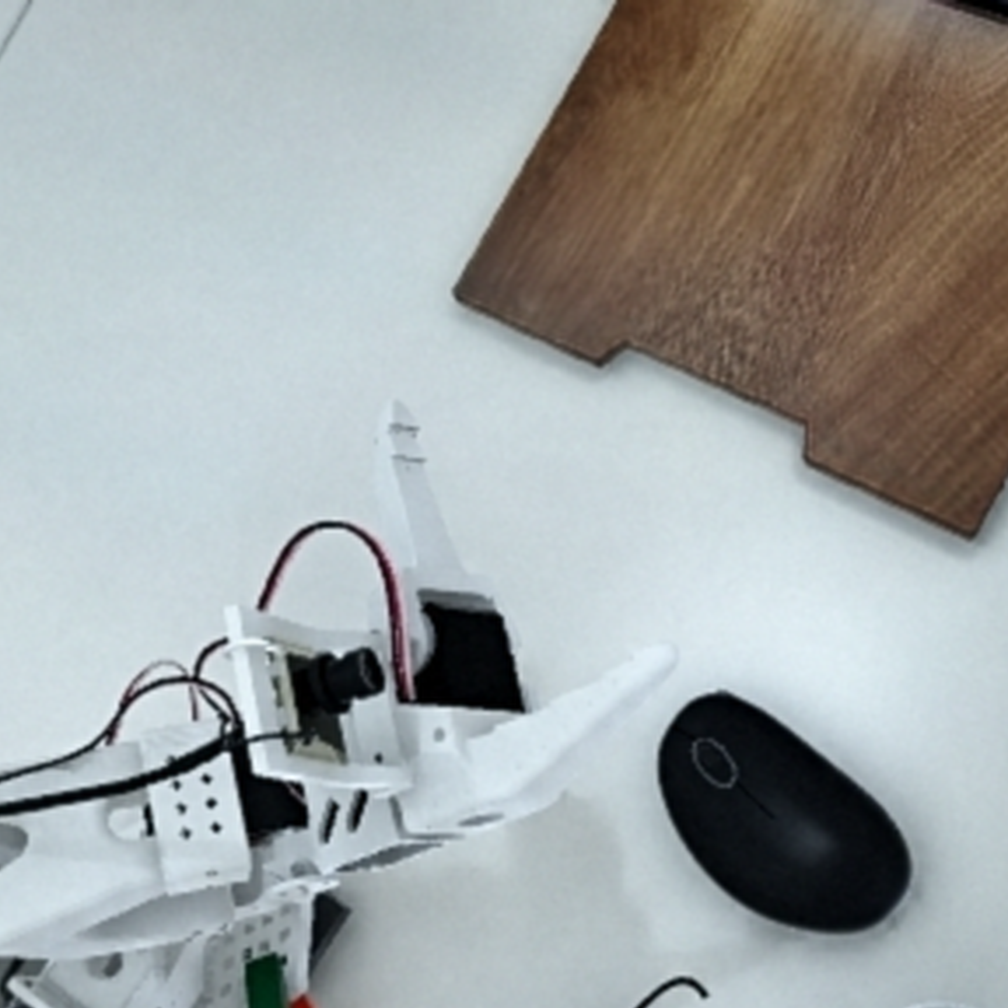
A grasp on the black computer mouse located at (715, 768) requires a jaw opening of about 6.7 cm.
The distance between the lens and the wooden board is 77.1 cm.
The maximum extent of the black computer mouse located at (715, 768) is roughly 11.4 cm.
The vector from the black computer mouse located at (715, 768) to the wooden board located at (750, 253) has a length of 22.7 cm.
